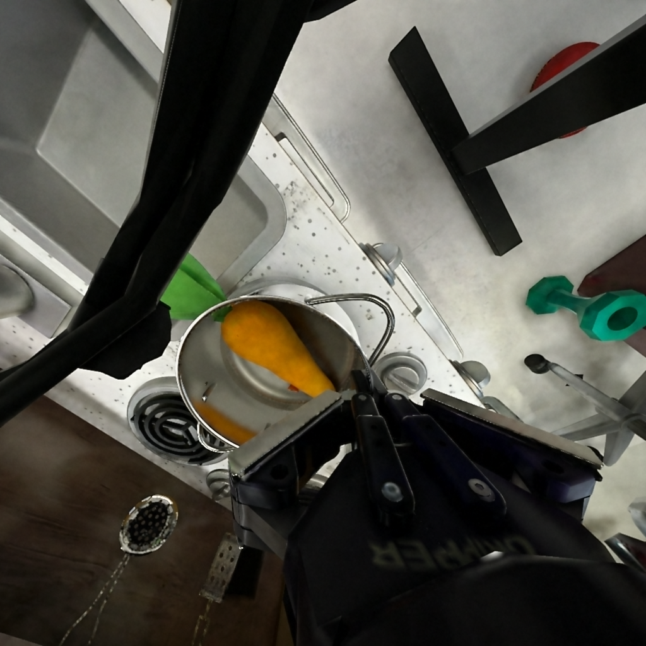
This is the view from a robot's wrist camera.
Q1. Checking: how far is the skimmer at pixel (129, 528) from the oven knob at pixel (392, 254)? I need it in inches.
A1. 15 in.

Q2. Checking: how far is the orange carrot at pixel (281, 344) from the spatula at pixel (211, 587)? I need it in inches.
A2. 11 in.

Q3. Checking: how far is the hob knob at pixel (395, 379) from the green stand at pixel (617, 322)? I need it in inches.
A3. 31 in.

